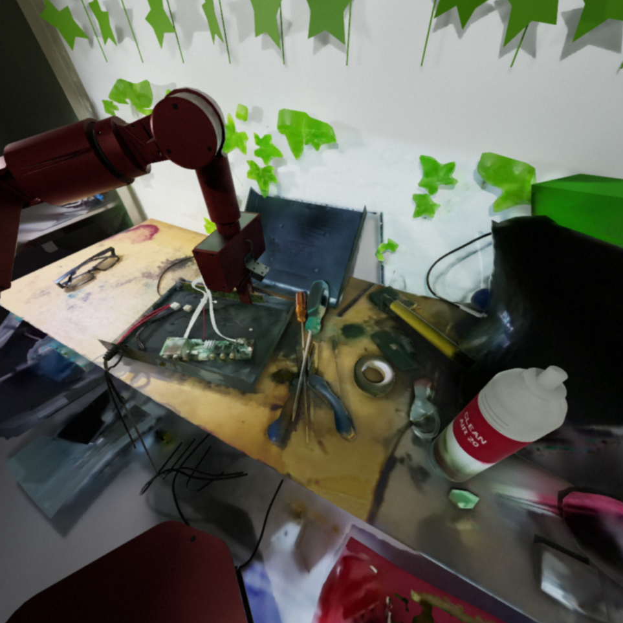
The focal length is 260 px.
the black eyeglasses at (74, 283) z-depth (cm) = 59.4
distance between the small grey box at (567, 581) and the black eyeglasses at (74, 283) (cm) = 92.2
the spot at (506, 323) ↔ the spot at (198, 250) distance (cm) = 48.9
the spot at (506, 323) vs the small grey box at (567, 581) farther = spot at (506, 323)
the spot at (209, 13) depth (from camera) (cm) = 40.3
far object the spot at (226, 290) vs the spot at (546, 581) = spot at (226, 290)
